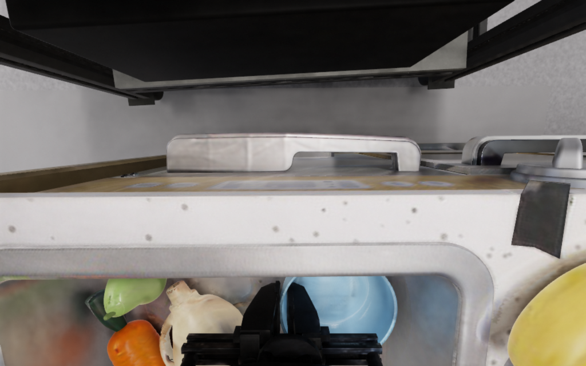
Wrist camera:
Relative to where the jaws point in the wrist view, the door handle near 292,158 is 8.8 cm up.
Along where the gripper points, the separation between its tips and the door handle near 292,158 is 9.0 cm.
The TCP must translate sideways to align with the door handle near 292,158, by 0.6 cm right.
